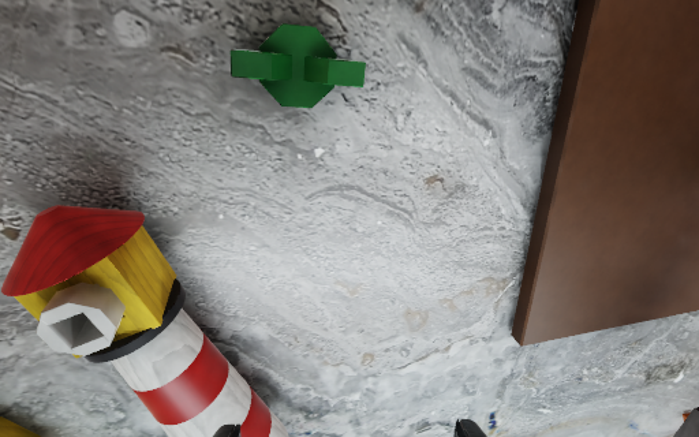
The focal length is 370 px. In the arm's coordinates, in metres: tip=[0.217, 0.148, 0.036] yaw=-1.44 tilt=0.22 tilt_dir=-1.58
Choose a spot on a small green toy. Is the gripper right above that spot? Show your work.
Small green toy: pixel (307, 68)
Spot straight below the gripper: (307, 263)
Error right in the image ~ 0.002 m
Error up in the image ~ 0.080 m
Image right, in the arm's axes = (cos(yaw), sin(yaw)) = (cos(-1.44), sin(-1.44)) = (0.130, -0.991)
Image up, in the arm's axes = (-sin(yaw), cos(yaw)) = (0.991, 0.130)
Move = error right * image right + error up * image up = 0.002 * (0.130, -0.991) + 0.080 * (0.991, 0.130) = (0.080, 0.008) m
Goal = tip + move = (0.217, 0.148) + (0.080, 0.008) = (0.297, 0.156) m
Distance to move = sqrt(0.080**2 + 0.008**2) = 0.080 m
Lined up (within 0.02 m)? 0.080 >= 0.02, so no
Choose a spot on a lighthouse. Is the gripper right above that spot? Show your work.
Lighthouse: pixel (111, 309)
Spot straight below the gripper: (307, 263)
Error right in the image ~ -0.060 m
Error up in the image ~ 0.019 m, after correcting for the viewing angle (in raw pixels, the point is below the landing spot)
Image right, in the arm's axes = (cos(yaw), sin(yaw)) = (cos(-1.44), sin(-1.44)) = (0.130, -0.991)
Image up, in the arm's axes = (-sin(yaw), cos(yaw)) = (0.991, 0.130)
Move = error right * image right + error up * image up = -0.060 * (0.130, -0.991) + 0.019 * (0.991, 0.130) = (0.011, 0.062) m
Goal = tip + move = (0.217, 0.148) + (0.011, 0.062) = (0.228, 0.210) m
Distance to move = sqrt(0.011**2 + 0.062**2) = 0.063 m
Lined up (within 0.02 m)? 0.063 >= 0.02, so no
